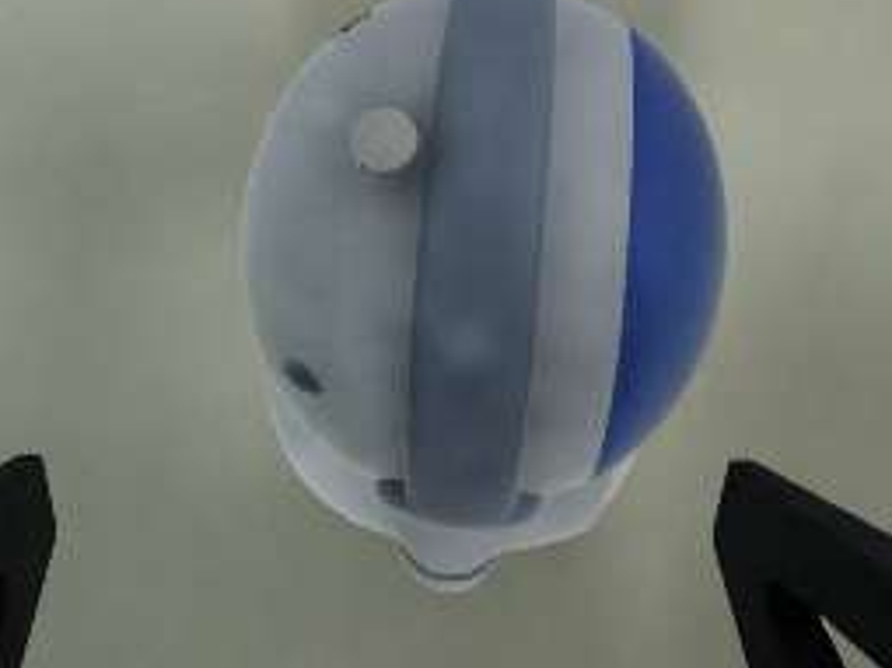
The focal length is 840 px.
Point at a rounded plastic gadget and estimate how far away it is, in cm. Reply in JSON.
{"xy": [449, 264], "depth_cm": 11.7}
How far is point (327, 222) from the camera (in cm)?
12.8
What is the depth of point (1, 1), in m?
0.37
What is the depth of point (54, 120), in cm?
34.8
